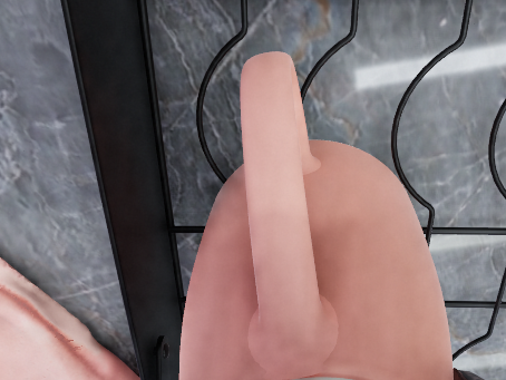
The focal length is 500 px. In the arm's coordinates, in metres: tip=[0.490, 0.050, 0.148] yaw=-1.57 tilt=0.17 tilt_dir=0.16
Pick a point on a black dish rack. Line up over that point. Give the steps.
Black dish rack: pixel (109, 19)
Going straight down, the gripper lands at: (315, 233)
Gap right in the picture ≈ -0.053 m
Gap up in the picture ≈ 0.085 m
Picture right, in the arm's axes = (cos(yaw), sin(yaw)) = (cos(-1.57), sin(-1.57)) = (0.001, -1.000)
Picture up, in the arm's axes = (-sin(yaw), cos(yaw)) = (1.000, 0.001)
Move = gap right × picture right + gap up × picture up = -0.053 × (0.001, -1.000) + 0.085 × (1.000, 0.001) = (0.085, 0.053) m
Goal = tip + move = (0.490, 0.050) + (0.085, 0.053) = (0.575, 0.103) m
Length of the move = √(0.085² + 0.053²) = 0.100 m
Lined up to begin with (within 0.02 m)? 0.100 ≥ 0.02, so no
